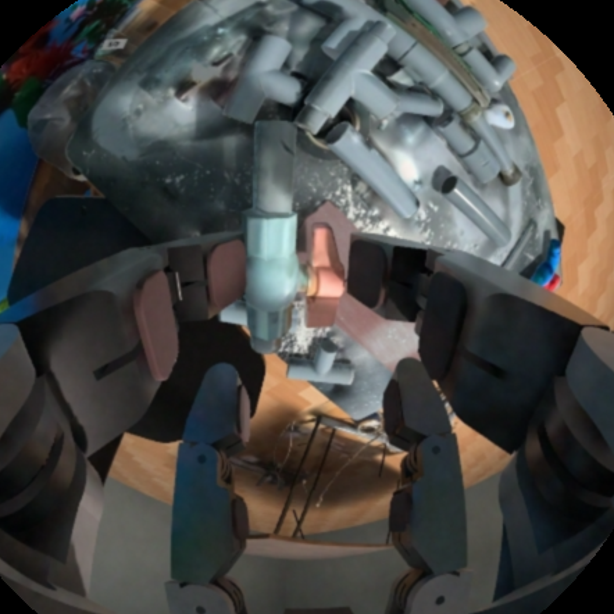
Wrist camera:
Input: Can you see whether point (360, 170) or the pale blue-green valve at (268, 266) is farther from the camera?
Output: point (360, 170)
Input: Point (179, 563) is how far from the camera?
Output: 6.9 cm
Input: The grey tee pipe fitting at (325, 370) is how far from the camera?
Output: 31.6 cm
Input: what is distance between the long grey pipe at (356, 150) and the grey tee pipe fitting at (325, 370)
Output: 24.1 cm
